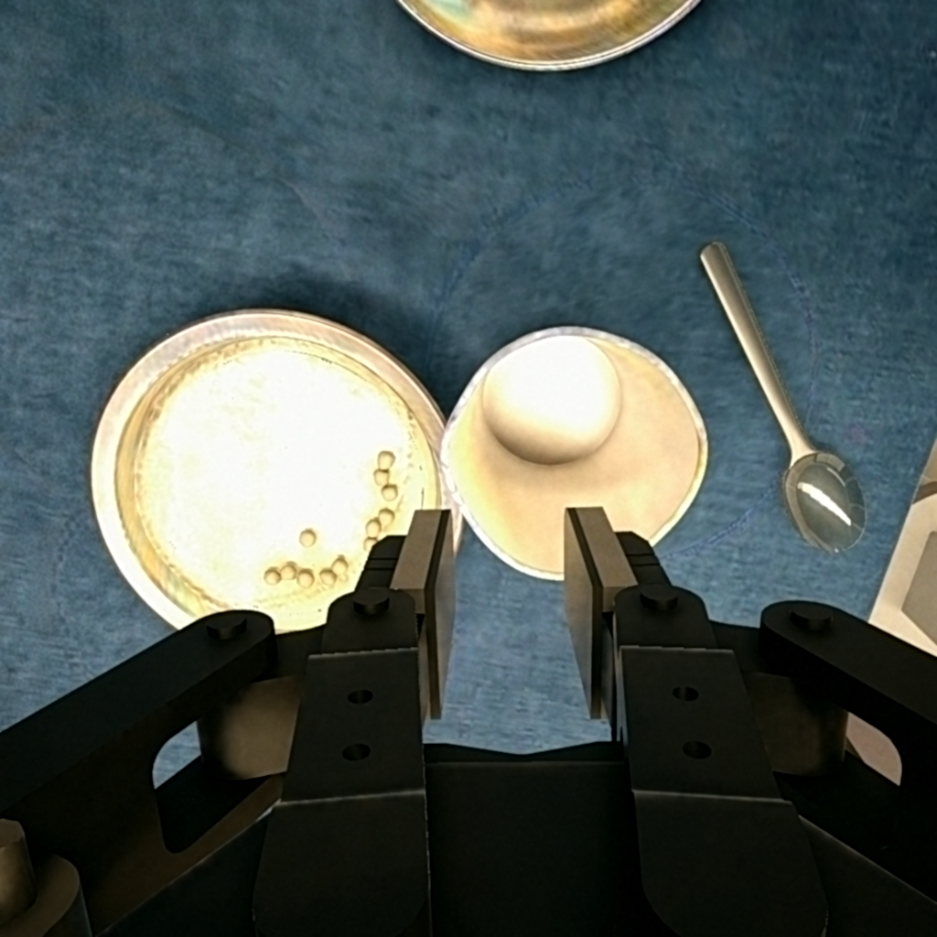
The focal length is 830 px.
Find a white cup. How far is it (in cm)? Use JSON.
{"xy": [582, 440], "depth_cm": 32.7}
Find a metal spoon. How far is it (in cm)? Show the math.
Position in the image: (819, 503)
Edges: (700, 252), (847, 547)
Span in pixels = √((847 - 700)² + (547 - 252)²) = 330 px
Physical span ≈ 13.3 cm
Depth = focal length × physical span / span in pixels = 830 × 13.3 / 330 = 33.5 cm
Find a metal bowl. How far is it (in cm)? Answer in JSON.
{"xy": [140, 414], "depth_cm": 30.2}
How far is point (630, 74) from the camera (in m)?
0.292
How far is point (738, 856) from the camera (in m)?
0.059
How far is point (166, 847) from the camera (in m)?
0.098
